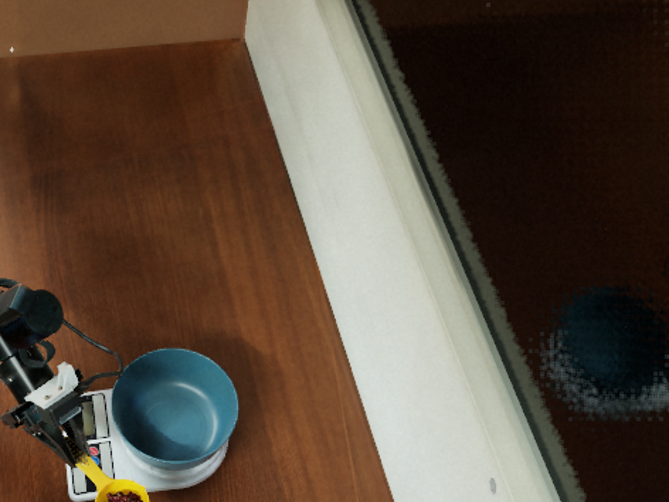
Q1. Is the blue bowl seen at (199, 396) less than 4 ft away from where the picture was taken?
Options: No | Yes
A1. No

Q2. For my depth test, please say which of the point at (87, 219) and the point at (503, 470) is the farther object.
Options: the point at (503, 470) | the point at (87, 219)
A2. the point at (87, 219)

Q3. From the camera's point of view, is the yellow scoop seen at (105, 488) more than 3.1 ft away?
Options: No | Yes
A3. Yes

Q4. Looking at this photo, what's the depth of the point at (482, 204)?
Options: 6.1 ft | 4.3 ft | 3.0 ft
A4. 4.3 ft

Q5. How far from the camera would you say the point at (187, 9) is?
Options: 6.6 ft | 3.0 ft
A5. 6.6 ft

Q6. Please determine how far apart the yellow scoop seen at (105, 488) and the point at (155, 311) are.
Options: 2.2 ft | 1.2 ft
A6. 1.2 ft

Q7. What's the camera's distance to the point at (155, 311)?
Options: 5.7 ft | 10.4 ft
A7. 5.7 ft

